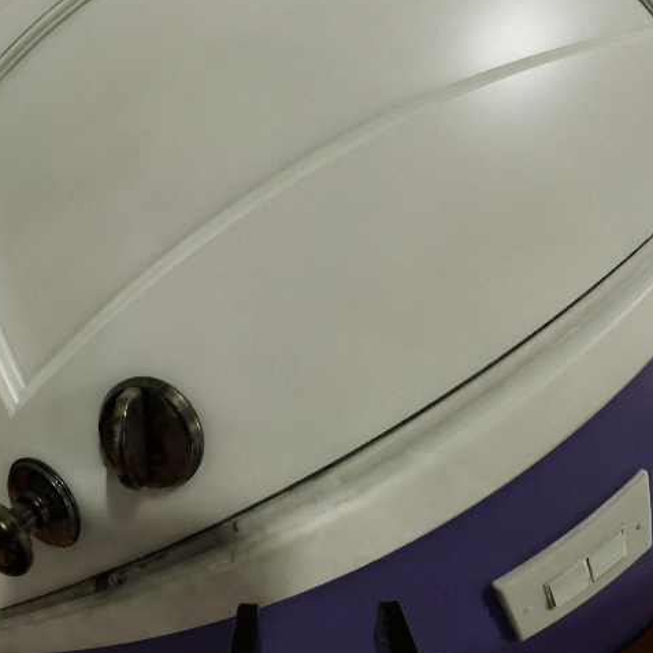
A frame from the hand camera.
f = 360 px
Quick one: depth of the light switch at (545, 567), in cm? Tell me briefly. I'd say 15.9 centimetres.
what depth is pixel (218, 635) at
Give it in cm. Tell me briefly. The camera is 17.1 centimetres from pixel (218, 635).
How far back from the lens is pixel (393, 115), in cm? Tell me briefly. Somewhere near 17.1 centimetres.
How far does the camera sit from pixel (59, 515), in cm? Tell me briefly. The depth is 15.8 centimetres.
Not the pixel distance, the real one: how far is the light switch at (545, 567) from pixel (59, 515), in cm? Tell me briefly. 30.2 centimetres
